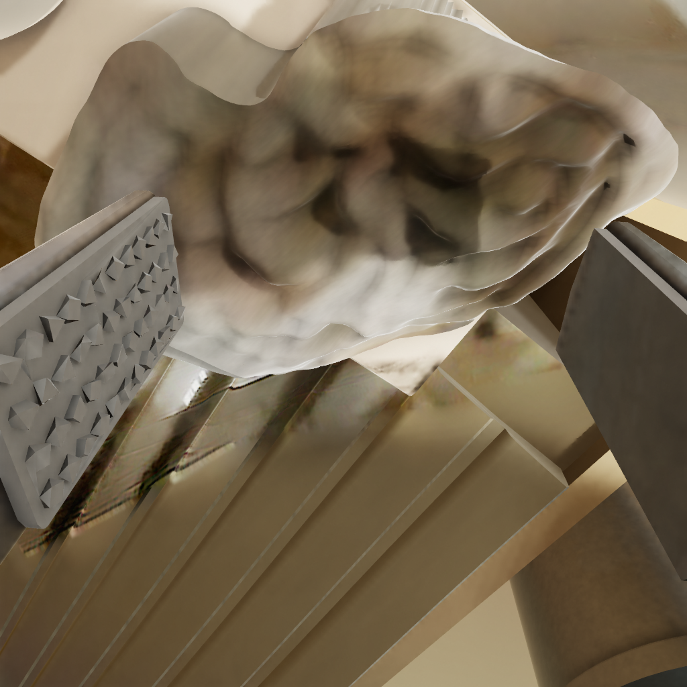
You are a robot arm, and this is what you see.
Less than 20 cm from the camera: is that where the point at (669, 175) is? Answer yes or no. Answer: Yes.
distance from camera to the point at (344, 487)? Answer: 22.8 cm.
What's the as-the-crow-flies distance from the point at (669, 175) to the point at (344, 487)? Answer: 16.7 cm.
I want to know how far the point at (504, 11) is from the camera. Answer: 31.6 cm.
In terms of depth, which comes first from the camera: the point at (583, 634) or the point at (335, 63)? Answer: The point at (335, 63).
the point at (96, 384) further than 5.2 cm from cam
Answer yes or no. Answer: Yes.
